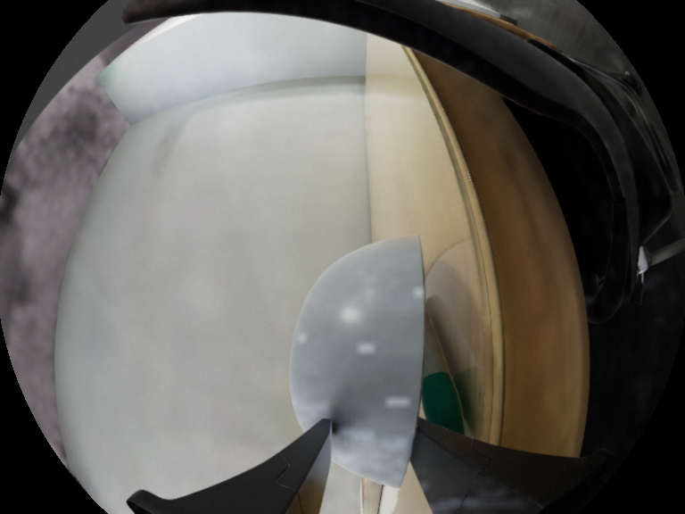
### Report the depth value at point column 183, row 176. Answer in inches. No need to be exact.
34 in

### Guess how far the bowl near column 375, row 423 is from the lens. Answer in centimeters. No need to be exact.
7 cm

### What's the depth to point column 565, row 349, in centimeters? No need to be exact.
8 cm

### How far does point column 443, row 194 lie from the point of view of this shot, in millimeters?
153 mm

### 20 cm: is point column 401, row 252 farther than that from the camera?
no

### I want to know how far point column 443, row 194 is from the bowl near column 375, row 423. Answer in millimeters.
144 mm

